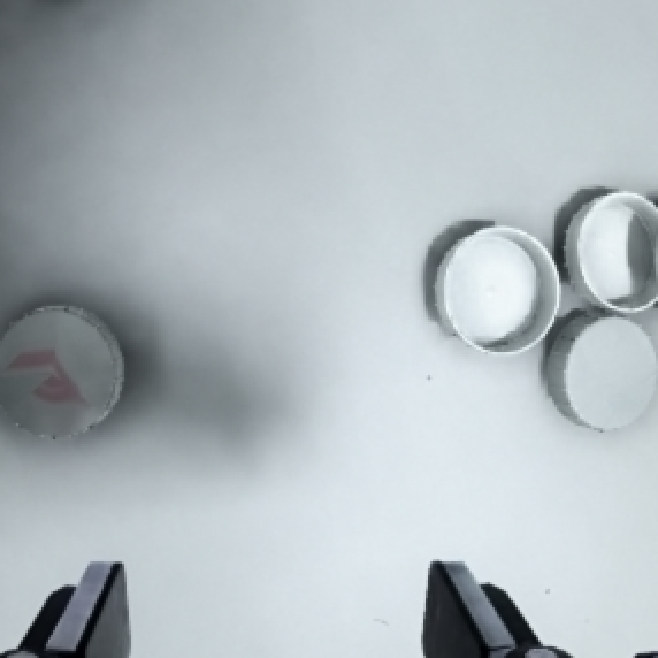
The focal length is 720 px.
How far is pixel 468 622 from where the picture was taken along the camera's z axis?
11.0 cm

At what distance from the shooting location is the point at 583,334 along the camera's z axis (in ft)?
0.739

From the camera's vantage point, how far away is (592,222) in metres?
0.236

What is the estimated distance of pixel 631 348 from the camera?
0.750 feet

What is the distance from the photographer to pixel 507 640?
0.104 m

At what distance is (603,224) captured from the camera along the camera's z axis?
236mm
